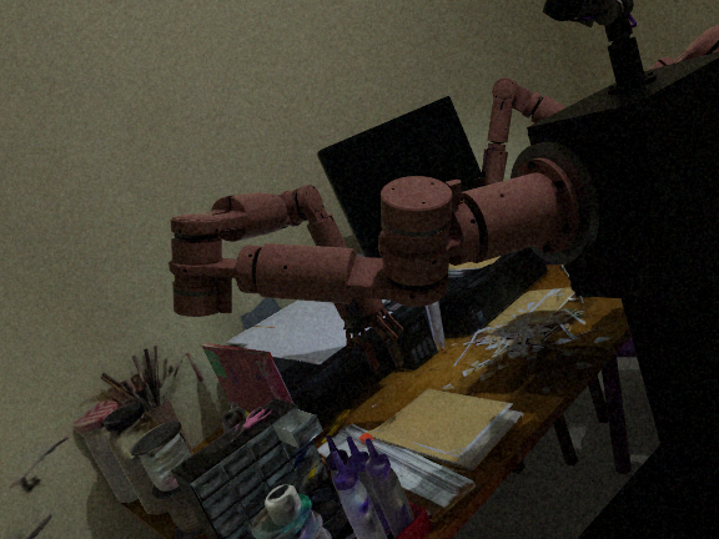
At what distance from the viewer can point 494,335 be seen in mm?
1351

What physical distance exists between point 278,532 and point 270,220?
17.30 inches

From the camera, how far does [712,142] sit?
0.842m

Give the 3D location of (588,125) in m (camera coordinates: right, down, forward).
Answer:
(0.307, -0.193, 0.805)

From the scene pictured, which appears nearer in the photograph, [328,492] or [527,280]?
[328,492]

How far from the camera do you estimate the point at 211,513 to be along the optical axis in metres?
0.917

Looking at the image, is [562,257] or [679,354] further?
[679,354]

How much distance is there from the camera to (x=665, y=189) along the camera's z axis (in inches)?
30.71

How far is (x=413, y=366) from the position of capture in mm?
1342

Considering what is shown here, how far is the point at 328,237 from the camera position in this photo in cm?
102.9

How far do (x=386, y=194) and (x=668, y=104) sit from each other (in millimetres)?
399

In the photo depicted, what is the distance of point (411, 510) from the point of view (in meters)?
0.857

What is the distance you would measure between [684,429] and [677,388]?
0.270ft

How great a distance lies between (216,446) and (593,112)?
2.457ft

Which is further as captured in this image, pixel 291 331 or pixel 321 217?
pixel 291 331

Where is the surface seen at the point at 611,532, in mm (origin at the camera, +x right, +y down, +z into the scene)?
(531, 555, 1266)

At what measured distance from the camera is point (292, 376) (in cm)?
122.0
